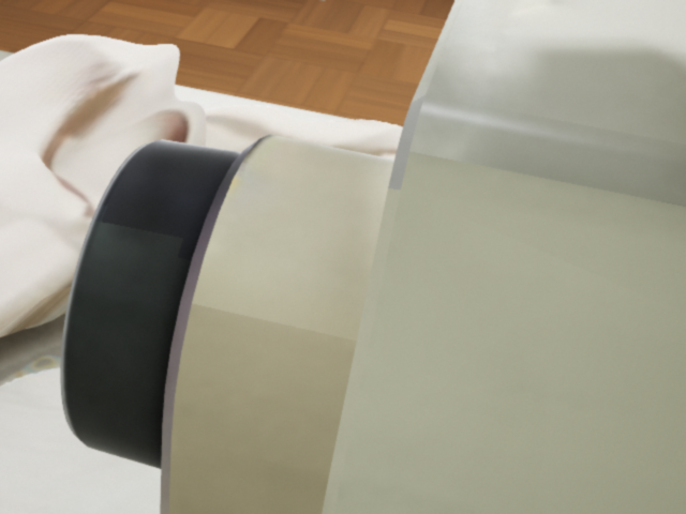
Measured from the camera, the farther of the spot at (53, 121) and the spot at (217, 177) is the spot at (53, 121).
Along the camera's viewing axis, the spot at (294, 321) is 16.8 cm out.
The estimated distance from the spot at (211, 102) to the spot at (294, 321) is 27.0 cm.
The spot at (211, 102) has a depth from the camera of 42.5 cm.
